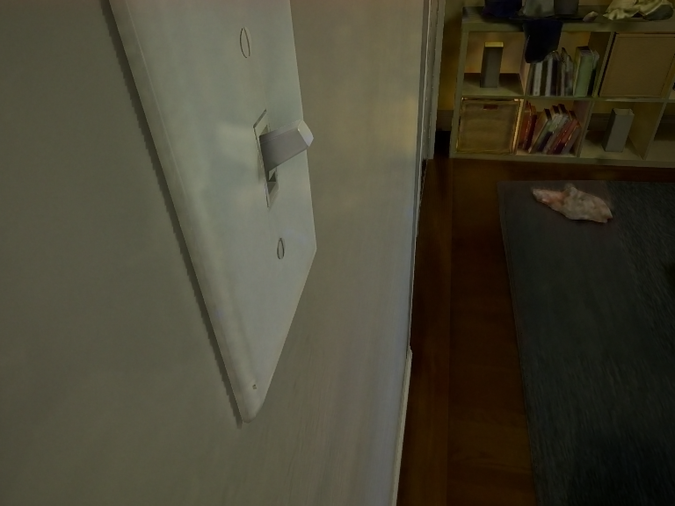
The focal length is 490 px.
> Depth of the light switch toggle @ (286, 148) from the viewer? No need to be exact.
approx. 5 inches
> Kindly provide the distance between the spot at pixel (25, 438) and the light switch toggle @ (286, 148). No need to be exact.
approx. 3 inches
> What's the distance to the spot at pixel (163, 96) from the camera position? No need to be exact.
approx. 3 inches
